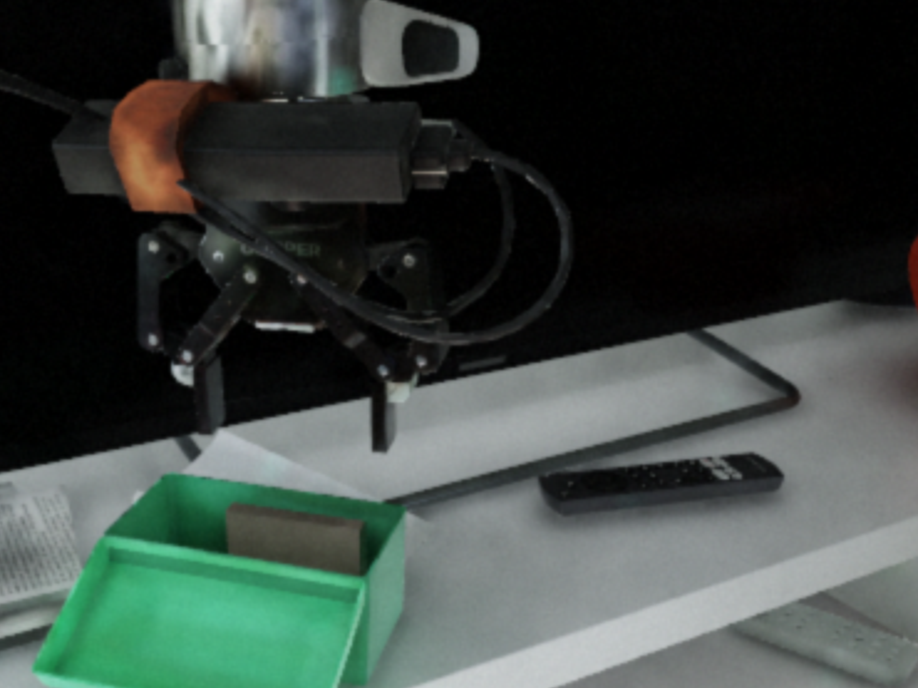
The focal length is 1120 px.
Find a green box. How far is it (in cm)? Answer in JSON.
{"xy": [167, 572], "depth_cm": 55.6}
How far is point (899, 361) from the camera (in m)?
0.94
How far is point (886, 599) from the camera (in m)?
0.93
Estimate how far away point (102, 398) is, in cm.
69.3
